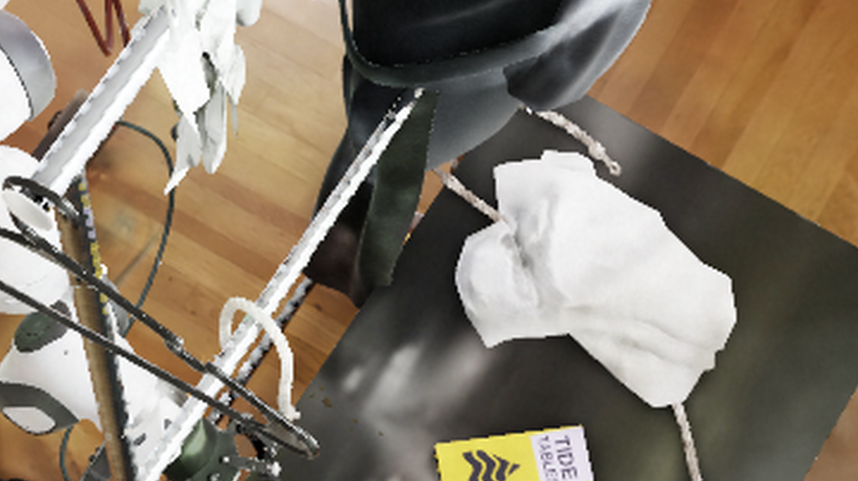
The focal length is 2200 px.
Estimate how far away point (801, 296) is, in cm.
267.9
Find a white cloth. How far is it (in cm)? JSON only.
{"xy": [566, 263], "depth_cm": 262.1}
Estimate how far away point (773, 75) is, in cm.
328.9
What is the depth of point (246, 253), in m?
3.140
